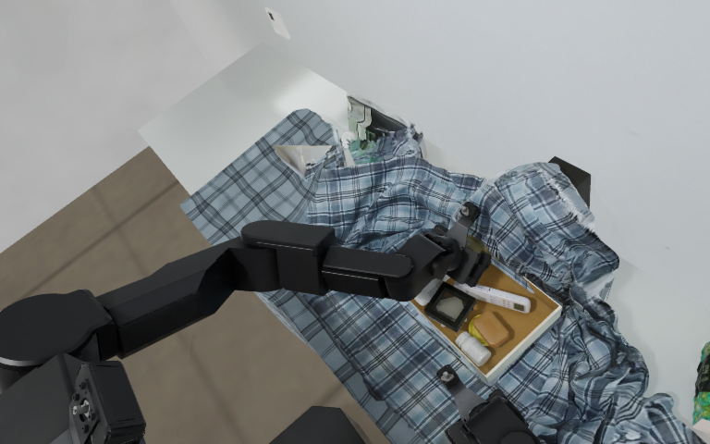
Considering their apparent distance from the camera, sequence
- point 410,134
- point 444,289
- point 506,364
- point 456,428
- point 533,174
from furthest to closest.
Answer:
point 410,134
point 444,289
point 506,364
point 533,174
point 456,428

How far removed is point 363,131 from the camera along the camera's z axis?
3.942 ft

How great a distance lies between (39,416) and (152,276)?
0.264 m

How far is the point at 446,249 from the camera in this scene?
81.6 cm

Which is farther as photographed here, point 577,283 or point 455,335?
point 455,335

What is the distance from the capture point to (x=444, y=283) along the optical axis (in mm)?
900

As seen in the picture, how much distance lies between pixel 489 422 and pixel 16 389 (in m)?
0.563

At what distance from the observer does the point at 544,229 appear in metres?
0.755

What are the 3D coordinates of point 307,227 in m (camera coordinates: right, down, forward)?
(-0.085, 0.009, 0.849)

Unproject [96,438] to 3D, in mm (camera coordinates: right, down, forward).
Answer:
(-232, 195, 425)

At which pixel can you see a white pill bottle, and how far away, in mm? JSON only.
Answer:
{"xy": [478, 356], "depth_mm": 833}

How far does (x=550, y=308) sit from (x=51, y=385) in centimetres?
78.0

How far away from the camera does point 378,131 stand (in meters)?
1.161

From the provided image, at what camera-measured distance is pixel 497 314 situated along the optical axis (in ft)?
2.958

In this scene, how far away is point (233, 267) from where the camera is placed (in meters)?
0.839

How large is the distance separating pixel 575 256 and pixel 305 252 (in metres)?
0.447

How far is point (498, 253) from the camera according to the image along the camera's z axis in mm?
906

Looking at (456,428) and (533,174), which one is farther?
(533,174)

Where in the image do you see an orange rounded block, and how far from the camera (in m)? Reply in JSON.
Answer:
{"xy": [485, 324], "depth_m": 0.866}
